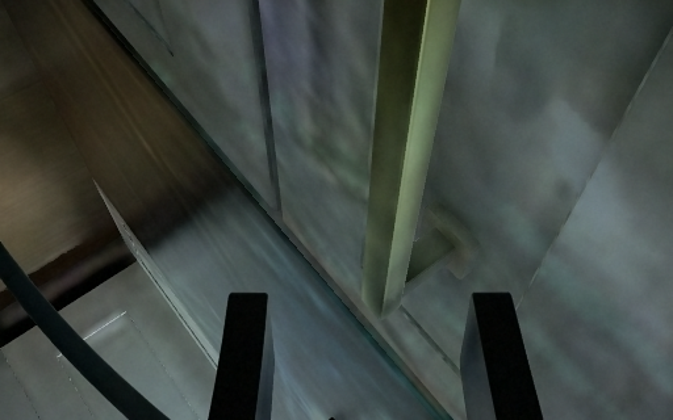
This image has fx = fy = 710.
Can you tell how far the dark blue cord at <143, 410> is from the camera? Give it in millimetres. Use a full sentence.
The camera sees the dark blue cord at <143, 410> at a depth of 231 millimetres.
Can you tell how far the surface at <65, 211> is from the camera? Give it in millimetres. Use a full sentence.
The camera sees the surface at <65, 211> at a depth of 1298 millimetres.
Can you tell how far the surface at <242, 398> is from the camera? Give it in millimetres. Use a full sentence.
The camera sees the surface at <242, 398> at a depth of 110 millimetres.
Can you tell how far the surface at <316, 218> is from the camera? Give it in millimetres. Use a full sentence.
The camera sees the surface at <316, 218> at a depth of 301 millimetres.
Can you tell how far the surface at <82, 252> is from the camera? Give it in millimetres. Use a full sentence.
The camera sees the surface at <82, 252> at a depth of 1417 millimetres.
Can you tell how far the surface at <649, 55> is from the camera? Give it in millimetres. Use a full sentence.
The camera sees the surface at <649, 55> at a depth of 116 millimetres.
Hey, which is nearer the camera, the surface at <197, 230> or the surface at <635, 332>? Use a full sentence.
Looking at the surface at <197, 230> and the surface at <635, 332>, the camera sits closer to the surface at <635, 332>.
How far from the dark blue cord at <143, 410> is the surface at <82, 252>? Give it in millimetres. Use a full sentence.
From the surface at <82, 252> to the dark blue cord at <143, 410> it is 1267 millimetres.
